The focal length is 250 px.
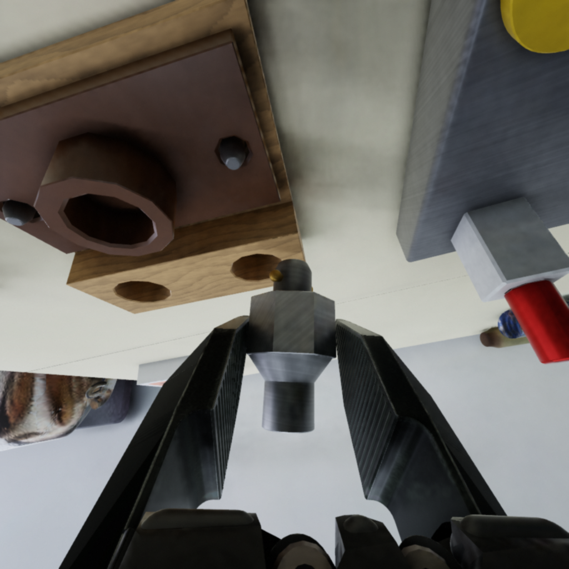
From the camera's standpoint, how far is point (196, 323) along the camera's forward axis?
27.1cm

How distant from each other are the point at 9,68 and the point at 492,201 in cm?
16.8

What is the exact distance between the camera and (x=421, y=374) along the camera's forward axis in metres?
0.565

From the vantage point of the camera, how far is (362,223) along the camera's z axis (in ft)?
0.497

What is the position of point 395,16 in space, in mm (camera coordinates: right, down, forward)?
(31, -75, 70)

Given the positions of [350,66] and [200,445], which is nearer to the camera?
[200,445]

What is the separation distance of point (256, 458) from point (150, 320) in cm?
52.3

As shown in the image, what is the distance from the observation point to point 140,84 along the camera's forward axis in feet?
0.205

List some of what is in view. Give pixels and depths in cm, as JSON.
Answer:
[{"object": "red cylinder", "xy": [547, 306], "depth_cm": 9.5}, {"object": "grey hexagonal plug", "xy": [289, 325], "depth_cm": 7.8}, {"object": "brown plate", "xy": [166, 118], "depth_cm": 7.0}]

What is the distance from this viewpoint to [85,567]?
29mm

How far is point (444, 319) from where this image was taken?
394mm

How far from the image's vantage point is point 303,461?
1.868 ft

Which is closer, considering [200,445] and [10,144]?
[200,445]

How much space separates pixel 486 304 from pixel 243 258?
363mm

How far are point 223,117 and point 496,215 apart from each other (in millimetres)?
117

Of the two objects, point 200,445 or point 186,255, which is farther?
point 186,255

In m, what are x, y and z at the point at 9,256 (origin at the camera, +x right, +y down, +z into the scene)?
(-0.151, -0.015, 0.139)

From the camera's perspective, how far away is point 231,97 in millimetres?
67
